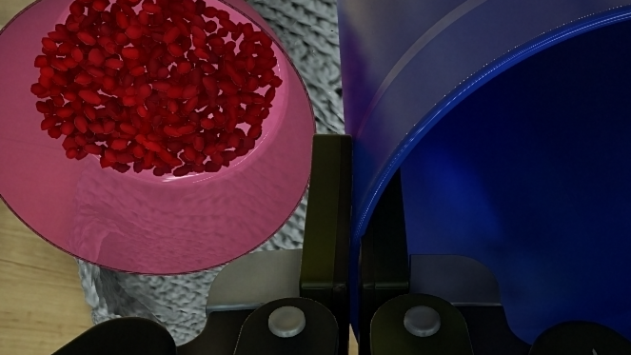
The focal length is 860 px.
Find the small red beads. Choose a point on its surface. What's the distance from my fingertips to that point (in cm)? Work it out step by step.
Where the fingertips would meet: pixel (357, 179), depth ≈ 15.0 cm
Small red beads: pixel (119, 31), depth ≈ 32.1 cm
Forward = object depth - fingertip depth = 32.1 - 15.0 = 17.1 cm
Right of the fingertips ≈ -9.1 cm
Down from the fingertips ≈ -3.9 cm
Distance = √(forward² + right² + down²) = √(17.1² + (-9.1)² + (-3.9)²) = 19.8 cm
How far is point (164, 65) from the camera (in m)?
0.334
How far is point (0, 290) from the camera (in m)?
0.398
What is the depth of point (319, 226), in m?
0.122
